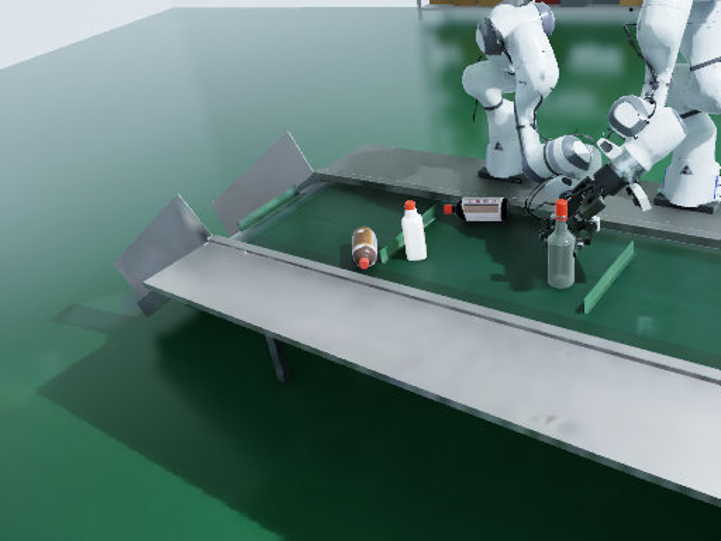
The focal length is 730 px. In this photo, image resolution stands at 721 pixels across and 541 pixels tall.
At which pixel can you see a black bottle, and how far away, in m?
(485, 204), 2.286 m

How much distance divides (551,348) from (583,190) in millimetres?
412

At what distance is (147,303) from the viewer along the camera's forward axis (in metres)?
3.05

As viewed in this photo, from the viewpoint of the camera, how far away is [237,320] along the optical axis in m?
2.07

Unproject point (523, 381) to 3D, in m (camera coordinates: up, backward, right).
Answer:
(-0.250, -1.660, 0.368)

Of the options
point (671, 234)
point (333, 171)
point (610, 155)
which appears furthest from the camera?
point (333, 171)

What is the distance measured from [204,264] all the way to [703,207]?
1.52m

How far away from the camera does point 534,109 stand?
79.36 inches

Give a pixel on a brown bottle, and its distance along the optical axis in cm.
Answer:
[361,245], 218.0 cm

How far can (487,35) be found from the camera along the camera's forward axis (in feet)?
6.66

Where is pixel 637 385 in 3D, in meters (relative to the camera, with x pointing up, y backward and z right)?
(-0.248, -1.587, 0.598)

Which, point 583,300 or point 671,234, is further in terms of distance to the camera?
point 671,234

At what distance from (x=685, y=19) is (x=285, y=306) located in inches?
49.23

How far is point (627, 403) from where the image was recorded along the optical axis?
1548 millimetres

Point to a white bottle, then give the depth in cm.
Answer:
(416, 243), 216.9 cm

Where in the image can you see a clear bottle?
(559, 238)

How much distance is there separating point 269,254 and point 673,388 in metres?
1.26

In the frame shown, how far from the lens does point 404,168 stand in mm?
2760

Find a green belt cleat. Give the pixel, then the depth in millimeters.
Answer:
(254, 219), 2642 millimeters

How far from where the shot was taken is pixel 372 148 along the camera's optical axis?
117.42 inches

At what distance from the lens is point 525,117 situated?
203.5 centimetres

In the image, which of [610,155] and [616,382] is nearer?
[616,382]
